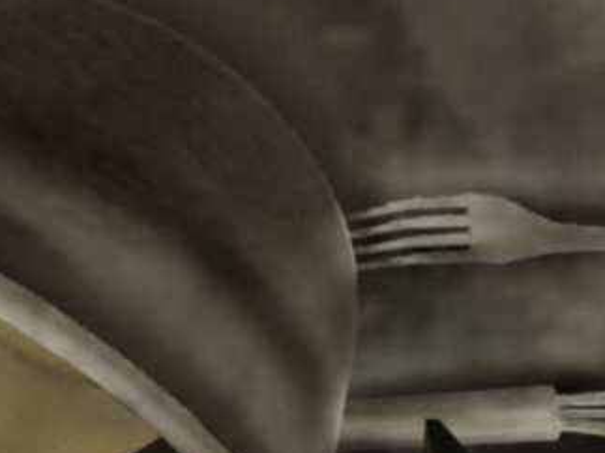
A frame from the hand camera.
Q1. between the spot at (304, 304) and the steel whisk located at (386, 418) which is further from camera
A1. steel whisk located at (386, 418)

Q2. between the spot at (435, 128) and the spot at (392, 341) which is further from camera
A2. spot at (392, 341)

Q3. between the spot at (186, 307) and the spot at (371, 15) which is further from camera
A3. spot at (371, 15)

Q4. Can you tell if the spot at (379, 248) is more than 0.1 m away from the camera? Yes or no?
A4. Yes

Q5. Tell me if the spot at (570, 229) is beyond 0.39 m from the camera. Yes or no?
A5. No

